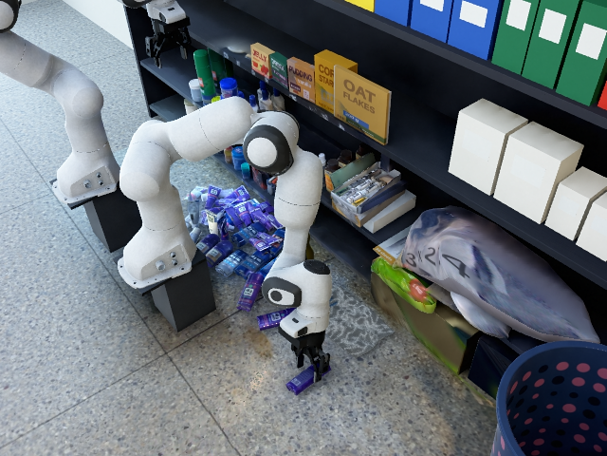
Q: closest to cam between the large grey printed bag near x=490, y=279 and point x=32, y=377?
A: The large grey printed bag near x=490, y=279
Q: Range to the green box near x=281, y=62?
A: 1.72 m
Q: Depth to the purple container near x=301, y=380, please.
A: 1.64 m
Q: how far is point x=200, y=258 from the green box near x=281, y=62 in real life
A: 0.61 m
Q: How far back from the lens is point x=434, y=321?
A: 1.64 m
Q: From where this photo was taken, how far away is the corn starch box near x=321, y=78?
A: 1.62 m
